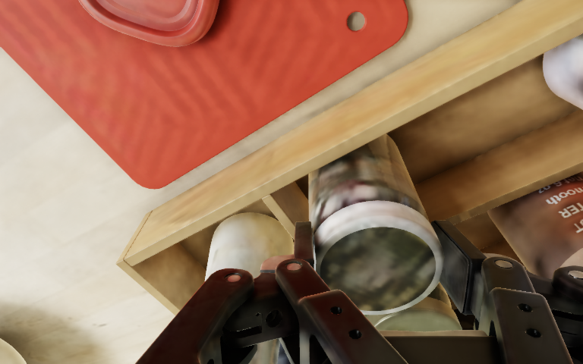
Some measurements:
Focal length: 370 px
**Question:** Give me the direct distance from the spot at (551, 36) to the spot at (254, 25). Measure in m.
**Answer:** 0.129 m

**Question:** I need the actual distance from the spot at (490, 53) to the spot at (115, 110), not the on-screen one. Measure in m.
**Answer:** 0.194 m

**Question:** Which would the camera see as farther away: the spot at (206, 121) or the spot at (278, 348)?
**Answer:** the spot at (206, 121)

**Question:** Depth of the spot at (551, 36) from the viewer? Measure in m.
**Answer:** 0.143 m

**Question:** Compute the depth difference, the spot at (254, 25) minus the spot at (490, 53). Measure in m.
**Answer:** 0.031 m

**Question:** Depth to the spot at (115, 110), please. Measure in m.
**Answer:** 0.212 m

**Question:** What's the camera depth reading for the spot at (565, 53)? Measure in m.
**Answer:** 0.169 m

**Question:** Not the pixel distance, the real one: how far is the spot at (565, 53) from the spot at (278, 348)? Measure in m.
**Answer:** 0.195 m

